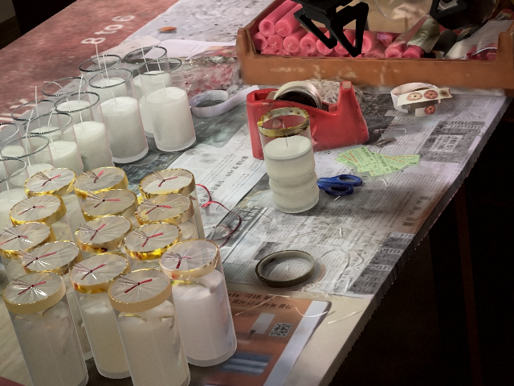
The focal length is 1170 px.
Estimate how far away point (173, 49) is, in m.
2.594
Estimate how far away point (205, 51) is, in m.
2.553
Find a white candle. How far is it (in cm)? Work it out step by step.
Position in the image: (167, 78)
Endpoints: (158, 58), (175, 151)
Size in the image = √((175 - 158)² + (151 - 58)²) = 95 px
Physical size ≈ 17.1 cm
Distance = focal length · physical size / size in the image = 1170 · 17.1 / 95 = 210.6 cm
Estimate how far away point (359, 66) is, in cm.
221.8
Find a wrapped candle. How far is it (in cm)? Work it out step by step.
Position in the image: (39, 308)
Endpoints: (17, 339), (74, 324)
Size in the image = √((74 - 17)² + (339 - 324)²) = 59 px
Physical size ≈ 7.4 cm
Distance = focal length · physical size / size in the image = 1170 · 7.4 / 59 = 146.7 cm
